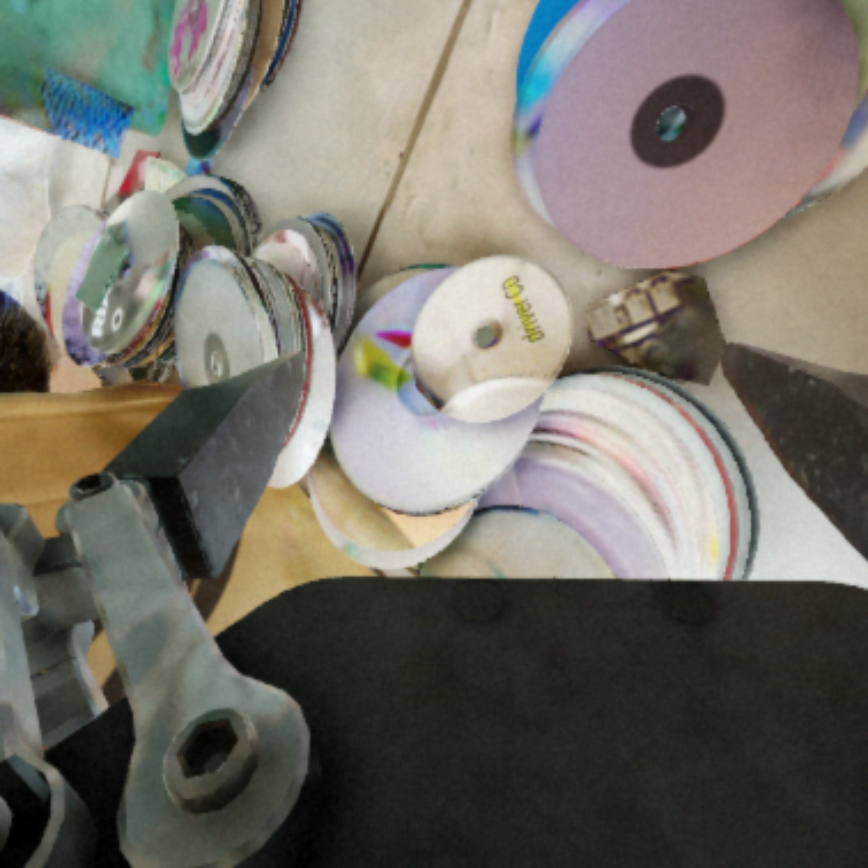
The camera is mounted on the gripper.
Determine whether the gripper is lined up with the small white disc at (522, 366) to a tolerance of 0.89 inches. no
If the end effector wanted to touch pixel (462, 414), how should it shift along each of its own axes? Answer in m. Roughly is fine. left by 0.01 meters, down by 0.06 meters and forward by 0.07 meters
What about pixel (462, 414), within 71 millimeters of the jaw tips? no
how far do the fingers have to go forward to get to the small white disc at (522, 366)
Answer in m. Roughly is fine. 0.07 meters
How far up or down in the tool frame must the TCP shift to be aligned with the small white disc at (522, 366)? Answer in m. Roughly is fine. down by 0.04 meters
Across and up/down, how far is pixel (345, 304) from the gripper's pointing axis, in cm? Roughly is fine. left by 8 centimeters and down by 4 centimeters
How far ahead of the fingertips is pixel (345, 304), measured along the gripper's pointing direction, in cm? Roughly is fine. 15 centimeters
